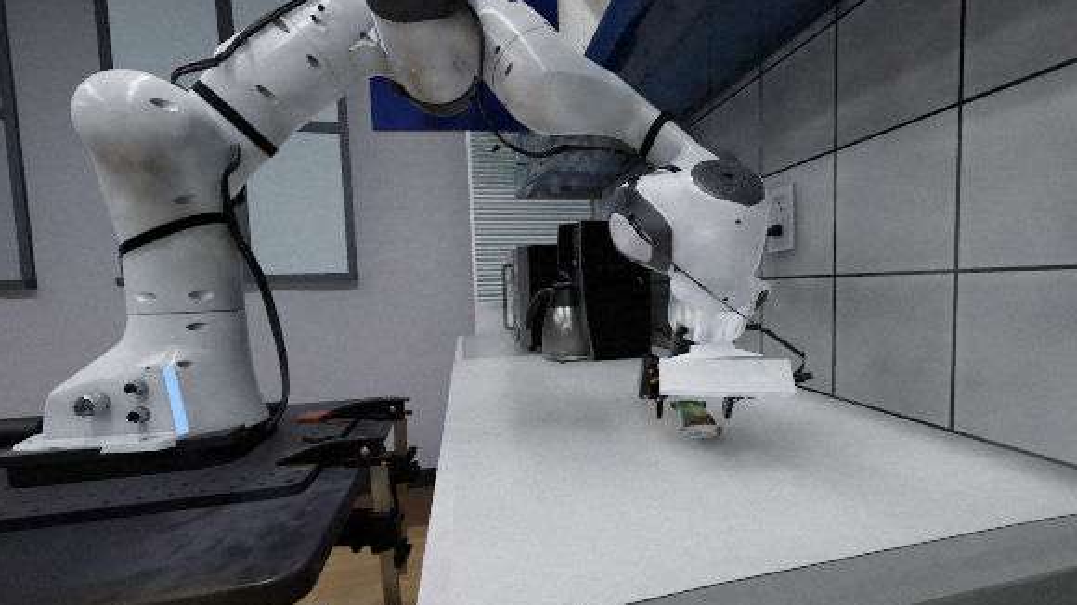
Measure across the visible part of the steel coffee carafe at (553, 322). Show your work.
Physical size ≈ 19.8 cm
Edge pixels: (546, 287), (560, 356)
Size in pixels = sqrt((560 - 546)^2 + (356 - 287)^2) = 70 px
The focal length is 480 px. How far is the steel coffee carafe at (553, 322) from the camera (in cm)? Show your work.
Distance = focal length * physical size / size in pixels = 480 * 19.8 / 70 = 135.8 cm
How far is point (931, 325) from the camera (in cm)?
63.0
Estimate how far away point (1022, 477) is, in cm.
47.0
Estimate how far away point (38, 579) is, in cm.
34.7
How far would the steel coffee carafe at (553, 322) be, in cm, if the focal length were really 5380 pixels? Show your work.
Distance = focal length * physical size / size in pixels = 5380 * 19.8 / 70 = 1521.8 cm
